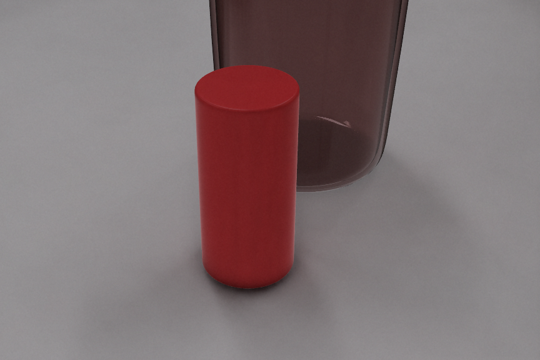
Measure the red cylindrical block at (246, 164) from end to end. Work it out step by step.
Real size ~ 6.4 cm
Edges: (246, 65), (246, 288)
Size in pixels = 288 - 65 = 223 px
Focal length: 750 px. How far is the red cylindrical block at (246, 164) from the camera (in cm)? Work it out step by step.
Distance from the camera = focal length * real size / size in pixels = 750 * 6.4 / 223 = 21.5 cm
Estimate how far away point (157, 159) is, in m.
0.279
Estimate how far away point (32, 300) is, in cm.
21.6
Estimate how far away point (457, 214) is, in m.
0.246
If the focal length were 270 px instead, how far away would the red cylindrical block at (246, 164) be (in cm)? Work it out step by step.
Distance from the camera = focal length * real size / size in pixels = 270 * 6.4 / 223 = 7.7 cm
